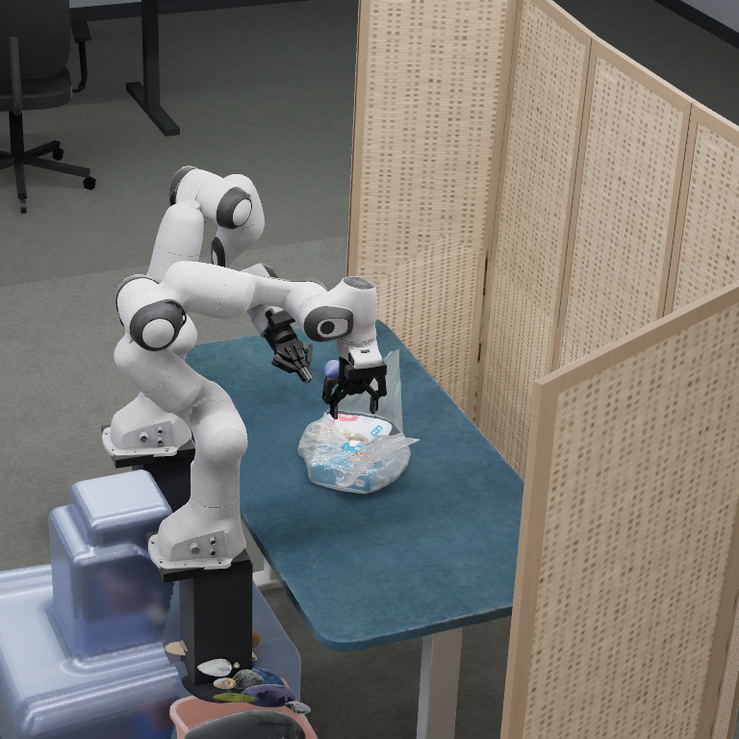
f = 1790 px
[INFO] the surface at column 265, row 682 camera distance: 4.21 m.
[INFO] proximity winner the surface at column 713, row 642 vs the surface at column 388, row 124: The surface at column 713, row 642.
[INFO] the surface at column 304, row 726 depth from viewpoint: 4.13 m.
